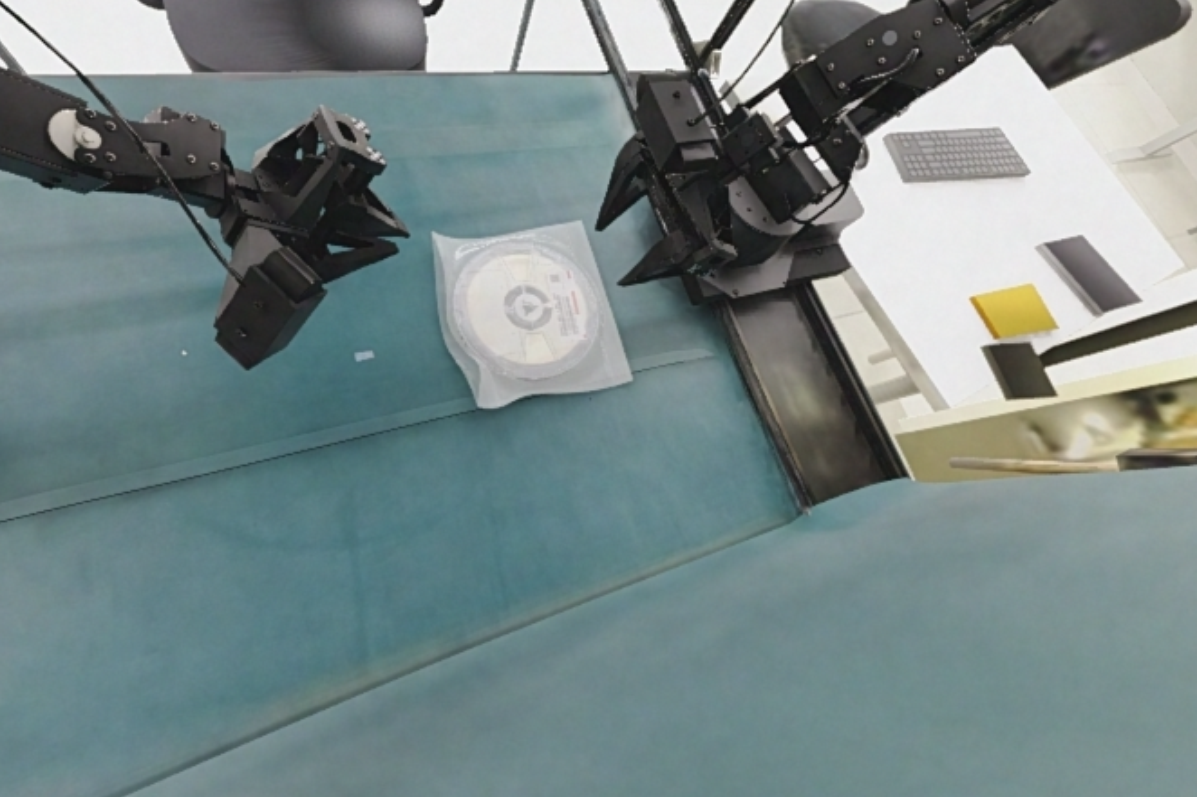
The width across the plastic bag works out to 21.3 centimetres.
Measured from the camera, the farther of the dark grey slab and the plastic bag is the dark grey slab.
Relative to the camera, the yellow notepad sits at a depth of 84.8 centimetres.
